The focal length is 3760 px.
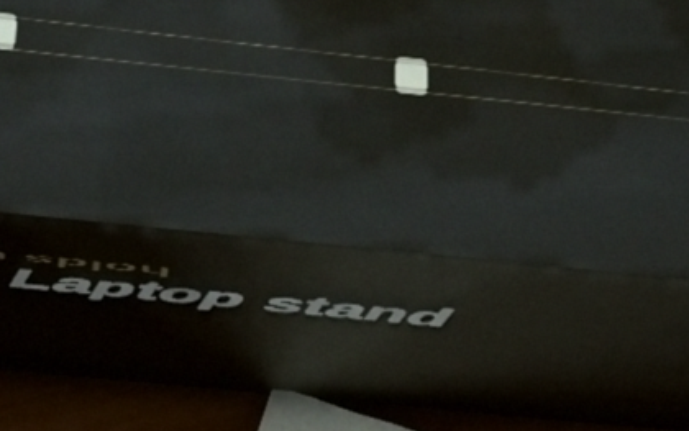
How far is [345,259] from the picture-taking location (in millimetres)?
759

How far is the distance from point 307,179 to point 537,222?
4.7cm

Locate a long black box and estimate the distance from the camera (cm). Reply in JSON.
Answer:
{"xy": [99, 82], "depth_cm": 76.6}

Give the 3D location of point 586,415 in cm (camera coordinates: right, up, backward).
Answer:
(5.2, -4.3, -81.3)

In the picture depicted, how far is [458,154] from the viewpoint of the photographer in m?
0.768

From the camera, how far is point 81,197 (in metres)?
0.752

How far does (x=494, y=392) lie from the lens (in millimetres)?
805

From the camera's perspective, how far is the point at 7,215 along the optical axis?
74.8 cm

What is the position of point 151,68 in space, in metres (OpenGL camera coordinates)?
(-0.039, 0.030, -0.770)

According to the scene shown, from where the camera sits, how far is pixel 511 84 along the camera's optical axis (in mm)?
779

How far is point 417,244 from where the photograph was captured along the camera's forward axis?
75.6 cm

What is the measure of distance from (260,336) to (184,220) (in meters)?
0.046

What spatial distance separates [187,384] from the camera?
2.648 ft
